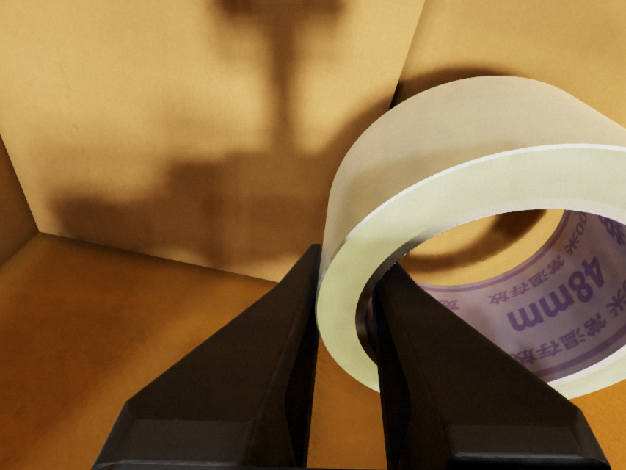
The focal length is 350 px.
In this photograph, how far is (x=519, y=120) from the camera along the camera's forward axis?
72mm

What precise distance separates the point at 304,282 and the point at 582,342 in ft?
0.313

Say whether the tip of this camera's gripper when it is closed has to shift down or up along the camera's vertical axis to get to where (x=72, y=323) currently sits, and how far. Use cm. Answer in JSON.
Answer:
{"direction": "down", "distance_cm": 2.9}

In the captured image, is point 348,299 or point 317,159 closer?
point 348,299

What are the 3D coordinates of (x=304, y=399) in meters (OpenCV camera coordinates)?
(-0.002, 0.044, 0.094)

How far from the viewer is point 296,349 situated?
0.071 metres

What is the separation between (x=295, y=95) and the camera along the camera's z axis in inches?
4.92

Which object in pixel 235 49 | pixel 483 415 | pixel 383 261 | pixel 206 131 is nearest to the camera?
pixel 483 415

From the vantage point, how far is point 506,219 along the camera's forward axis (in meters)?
0.159

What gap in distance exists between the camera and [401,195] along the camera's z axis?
2.83 inches

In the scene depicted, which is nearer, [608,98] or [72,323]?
[608,98]

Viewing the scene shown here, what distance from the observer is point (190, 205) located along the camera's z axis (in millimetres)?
162

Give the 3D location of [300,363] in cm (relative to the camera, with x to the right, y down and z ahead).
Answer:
(-0.3, 3.6, 9.8)

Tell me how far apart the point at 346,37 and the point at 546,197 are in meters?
0.080

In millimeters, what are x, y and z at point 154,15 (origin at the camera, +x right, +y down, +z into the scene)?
(-51, -71, 115)

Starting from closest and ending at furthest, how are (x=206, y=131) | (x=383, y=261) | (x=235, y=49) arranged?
(x=383, y=261), (x=235, y=49), (x=206, y=131)

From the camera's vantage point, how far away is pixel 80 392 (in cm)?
13.3

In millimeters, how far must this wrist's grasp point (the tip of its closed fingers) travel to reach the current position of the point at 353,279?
30

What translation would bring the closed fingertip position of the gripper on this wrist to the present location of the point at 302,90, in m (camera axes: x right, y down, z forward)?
(-0.015, -0.059, 0.005)

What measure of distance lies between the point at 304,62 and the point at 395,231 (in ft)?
0.242

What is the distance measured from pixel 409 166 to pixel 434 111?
0.082ft

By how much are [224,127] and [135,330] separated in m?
0.095

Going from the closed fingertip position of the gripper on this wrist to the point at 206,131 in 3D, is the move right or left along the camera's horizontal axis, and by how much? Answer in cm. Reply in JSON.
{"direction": "left", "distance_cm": 5.3}

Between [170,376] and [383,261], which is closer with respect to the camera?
[170,376]

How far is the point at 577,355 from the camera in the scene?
4.19 inches

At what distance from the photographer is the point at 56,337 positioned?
0.147 meters

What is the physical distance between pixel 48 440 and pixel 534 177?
0.163m
